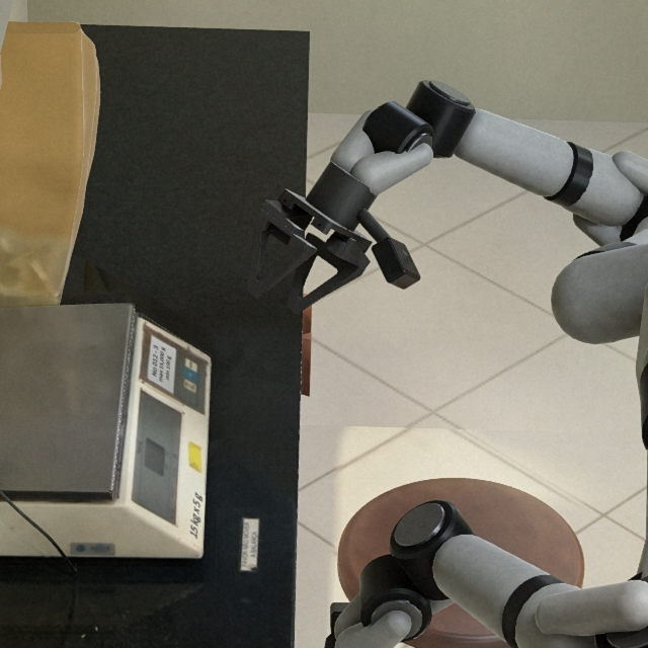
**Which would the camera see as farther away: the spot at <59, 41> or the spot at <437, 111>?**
spot at <59, 41>

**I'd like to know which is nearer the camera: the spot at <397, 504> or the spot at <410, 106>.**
spot at <410, 106>

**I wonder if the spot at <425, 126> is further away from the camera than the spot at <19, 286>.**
no

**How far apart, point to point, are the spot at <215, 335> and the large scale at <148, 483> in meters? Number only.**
0.38

